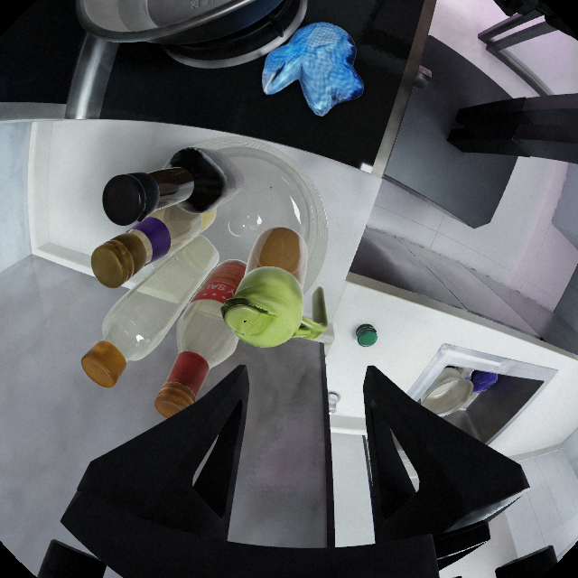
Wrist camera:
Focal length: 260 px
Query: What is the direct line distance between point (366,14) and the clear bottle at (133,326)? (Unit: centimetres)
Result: 46.3
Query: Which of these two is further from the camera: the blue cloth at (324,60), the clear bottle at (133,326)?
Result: blue cloth
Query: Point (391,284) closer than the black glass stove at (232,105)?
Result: No.
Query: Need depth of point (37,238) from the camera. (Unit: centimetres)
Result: 35.0
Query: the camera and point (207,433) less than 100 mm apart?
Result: Yes.
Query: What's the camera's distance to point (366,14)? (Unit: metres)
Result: 0.209
